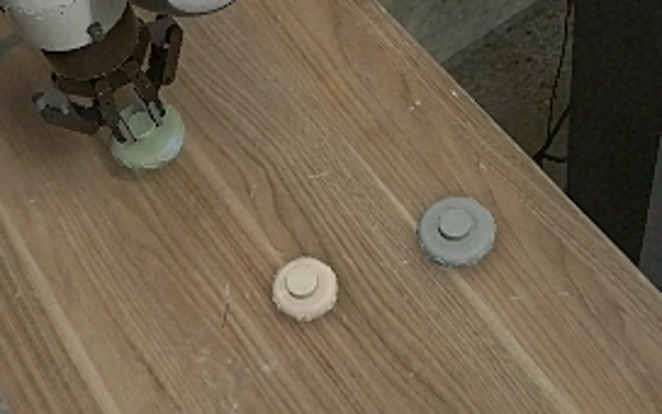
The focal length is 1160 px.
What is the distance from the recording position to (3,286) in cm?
98.8

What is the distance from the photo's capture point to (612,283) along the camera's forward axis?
3.001ft

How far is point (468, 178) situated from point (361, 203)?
0.090 metres

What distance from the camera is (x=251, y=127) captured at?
102.8 centimetres

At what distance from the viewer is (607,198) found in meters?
1.530

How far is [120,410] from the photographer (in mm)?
920

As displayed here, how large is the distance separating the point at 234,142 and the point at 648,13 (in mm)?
432

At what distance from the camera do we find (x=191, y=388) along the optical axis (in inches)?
36.25

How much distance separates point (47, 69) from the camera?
1093 millimetres

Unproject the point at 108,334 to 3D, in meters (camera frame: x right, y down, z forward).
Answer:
(-0.183, 0.105, 0.952)

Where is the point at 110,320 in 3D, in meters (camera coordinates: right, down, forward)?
(-0.183, 0.094, 0.958)

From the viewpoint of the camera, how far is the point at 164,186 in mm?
1012

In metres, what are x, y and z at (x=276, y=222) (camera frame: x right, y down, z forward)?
(-0.047, 0.013, 0.979)

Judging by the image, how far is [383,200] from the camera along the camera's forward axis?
0.975m
